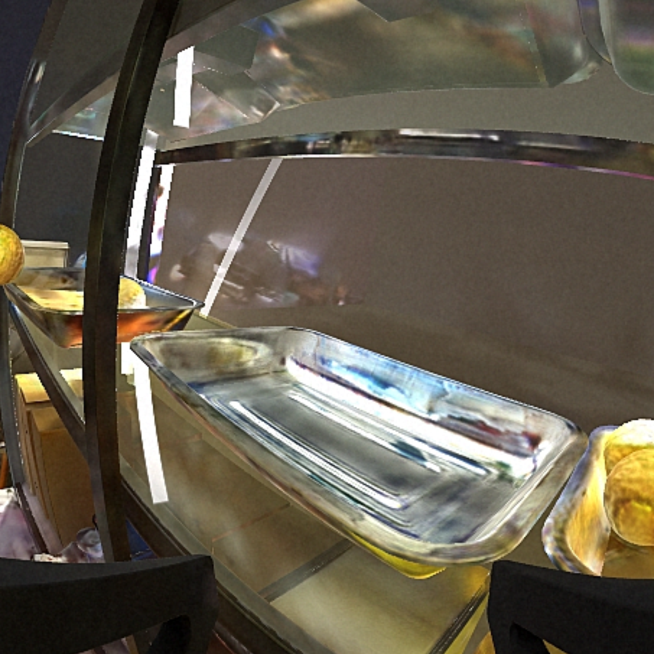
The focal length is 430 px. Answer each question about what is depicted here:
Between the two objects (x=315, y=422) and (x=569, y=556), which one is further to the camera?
(x=315, y=422)

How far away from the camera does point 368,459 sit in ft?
0.859

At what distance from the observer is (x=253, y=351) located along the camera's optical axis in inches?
15.40

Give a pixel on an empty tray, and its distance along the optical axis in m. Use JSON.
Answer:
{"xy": [469, 478], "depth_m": 0.246}

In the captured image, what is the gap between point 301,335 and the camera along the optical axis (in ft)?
1.385

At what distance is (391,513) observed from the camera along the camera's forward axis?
0.677 feet

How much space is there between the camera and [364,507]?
0.210m

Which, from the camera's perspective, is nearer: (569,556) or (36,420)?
(569,556)

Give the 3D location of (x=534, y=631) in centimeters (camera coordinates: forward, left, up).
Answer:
(4.6, -2.9, -4.6)

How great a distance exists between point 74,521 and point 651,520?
0.637 meters

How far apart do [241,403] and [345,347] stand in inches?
4.46

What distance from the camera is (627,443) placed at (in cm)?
20.3

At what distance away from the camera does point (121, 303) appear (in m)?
0.425

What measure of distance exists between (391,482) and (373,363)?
5.51 inches

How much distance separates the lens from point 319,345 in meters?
0.407

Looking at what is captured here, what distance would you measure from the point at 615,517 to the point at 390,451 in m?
0.151

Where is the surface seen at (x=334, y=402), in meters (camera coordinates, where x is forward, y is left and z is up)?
(0.352, -0.006, -0.063)

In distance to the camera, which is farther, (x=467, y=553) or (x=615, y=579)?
(x=467, y=553)
